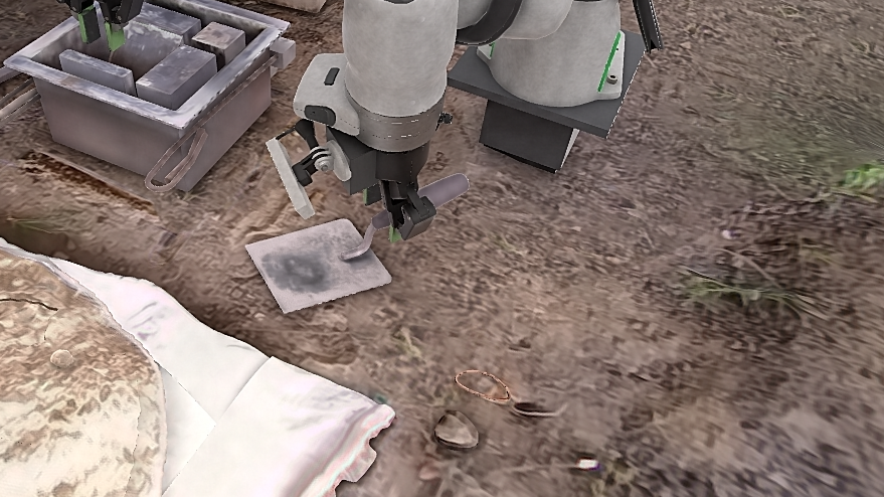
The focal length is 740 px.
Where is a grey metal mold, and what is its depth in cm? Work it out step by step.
Location: (161, 128)
Edge pixels: (33, 41), (256, 119)
Apparent size = √((256 − 33)² + (119 − 41)²) = 236 px
Actual size ≈ 28.0 cm
Depth = focal length × actual size ÷ apparent size = 740 × 28.0 ÷ 236 = 87.8 cm
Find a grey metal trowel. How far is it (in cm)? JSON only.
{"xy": [310, 254], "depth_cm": 83.4}
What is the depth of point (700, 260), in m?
0.900
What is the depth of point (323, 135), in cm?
100.6
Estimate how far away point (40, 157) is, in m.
0.909
